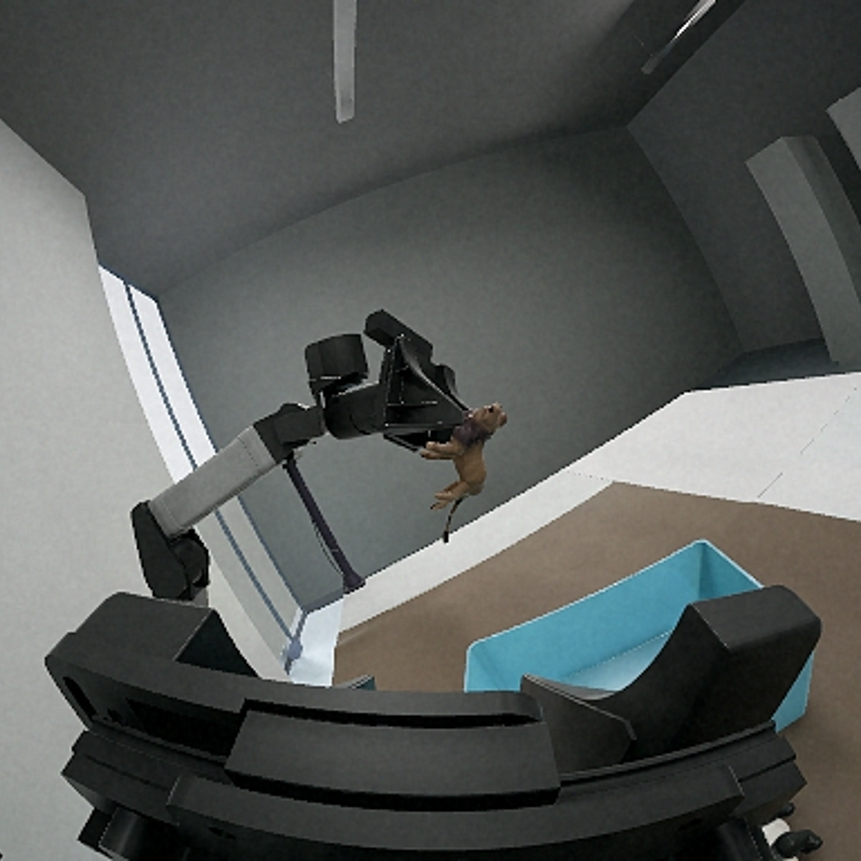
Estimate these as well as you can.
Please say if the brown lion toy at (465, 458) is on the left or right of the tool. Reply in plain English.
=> The brown lion toy at (465, 458) lies to the gripper's right.
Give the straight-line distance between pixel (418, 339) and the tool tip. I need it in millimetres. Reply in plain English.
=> Straight-line range from the fingertips to pixel (418, 339): 424 millimeters.
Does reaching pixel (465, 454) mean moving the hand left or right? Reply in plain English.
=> To reach pixel (465, 454), the hand has to go right.
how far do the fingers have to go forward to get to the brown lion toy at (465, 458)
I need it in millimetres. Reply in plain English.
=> The axial distance from the jaws to the brown lion toy at (465, 458) is 251 millimeters.
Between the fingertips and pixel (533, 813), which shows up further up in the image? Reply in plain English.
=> The fingertips are further up in the image.
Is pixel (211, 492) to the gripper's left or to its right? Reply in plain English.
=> Aligning the TCP with pixel (211, 492) requires a shift to the left.
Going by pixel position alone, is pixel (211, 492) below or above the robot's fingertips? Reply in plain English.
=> In the image, pixel (211, 492) is above the robot's fingertips.
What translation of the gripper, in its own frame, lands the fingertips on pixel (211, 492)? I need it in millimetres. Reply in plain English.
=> The fingertips will meet pixel (211, 492) after a gripper-frame move of 278 millimeters left, 78 millimeters down and 321 millimeters forward.
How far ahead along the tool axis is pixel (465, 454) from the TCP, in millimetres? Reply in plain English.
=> Along where the gripper points, the separation between its tips and pixel (465, 454) is 251 millimeters.
